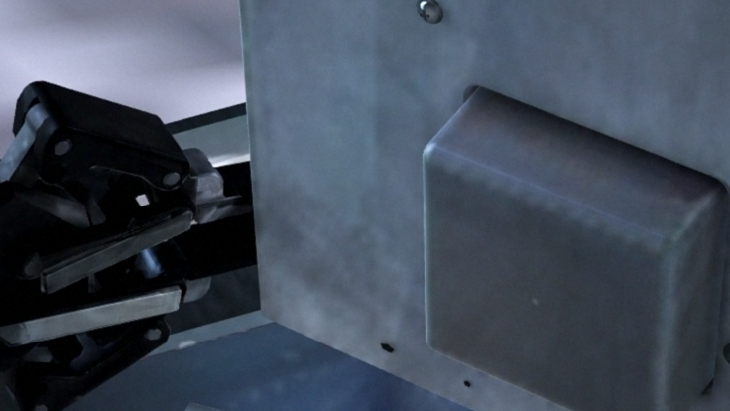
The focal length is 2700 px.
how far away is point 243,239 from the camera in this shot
~96.0 centimeters
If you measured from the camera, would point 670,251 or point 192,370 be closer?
point 670,251
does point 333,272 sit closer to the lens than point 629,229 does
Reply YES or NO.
NO
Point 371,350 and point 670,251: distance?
~17.9 centimeters
